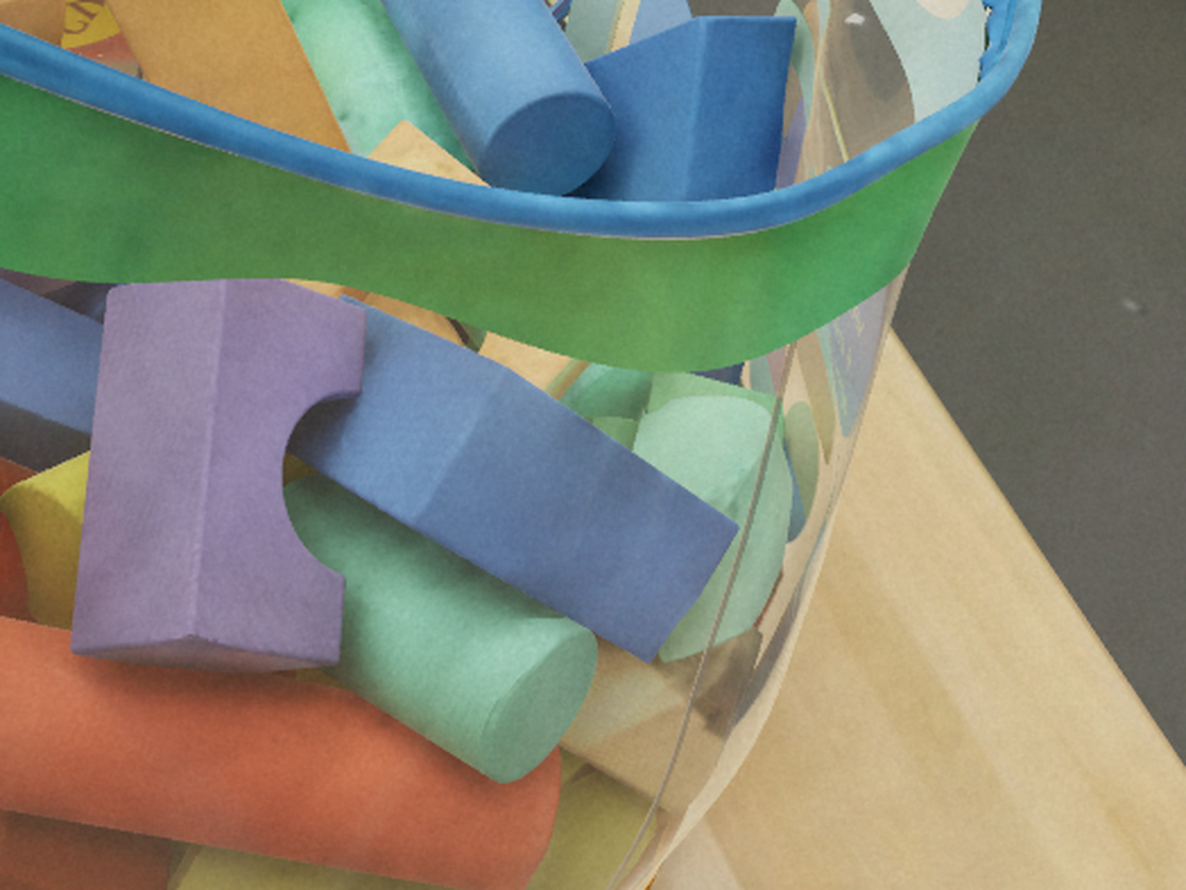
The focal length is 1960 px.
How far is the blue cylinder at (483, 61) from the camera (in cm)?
52.1
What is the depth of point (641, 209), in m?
0.300
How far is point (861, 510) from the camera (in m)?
0.700
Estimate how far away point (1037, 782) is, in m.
0.648
